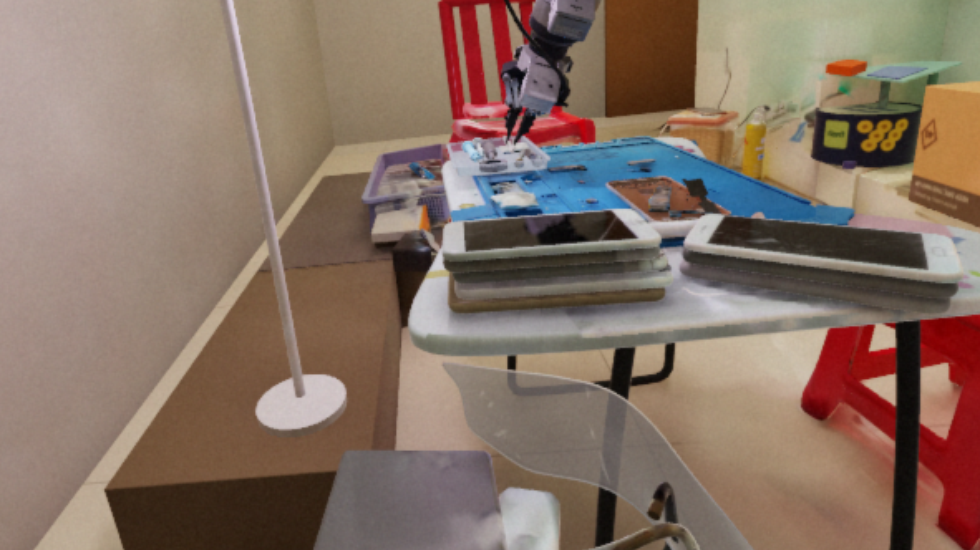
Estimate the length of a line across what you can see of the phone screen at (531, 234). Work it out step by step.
Real size ~ 15.6 cm
Edges: (442, 241), (653, 226)
Size in the image = sqrt((653 - 442)**2 + (241 - 226)**2) = 212 px
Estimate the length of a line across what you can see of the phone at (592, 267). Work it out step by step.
Real size ~ 15.1 cm
Edges: (457, 282), (668, 259)
Size in the image = sqrt((668 - 457)**2 + (282 - 259)**2) = 212 px
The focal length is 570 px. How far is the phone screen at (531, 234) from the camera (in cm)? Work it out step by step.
Depth = focal length * real size / size in the image = 570 * 15.6 / 212 = 41.9 cm
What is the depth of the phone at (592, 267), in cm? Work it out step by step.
Depth = focal length * real size / size in the image = 570 * 15.1 / 212 = 40.6 cm
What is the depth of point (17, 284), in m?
0.821
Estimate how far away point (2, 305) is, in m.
0.790
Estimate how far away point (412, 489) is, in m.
0.333
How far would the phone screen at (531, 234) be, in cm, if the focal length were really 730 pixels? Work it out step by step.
Depth = focal length * real size / size in the image = 730 * 15.6 / 212 = 53.7 cm
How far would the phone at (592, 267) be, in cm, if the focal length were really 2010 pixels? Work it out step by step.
Depth = focal length * real size / size in the image = 2010 * 15.1 / 212 = 143.2 cm
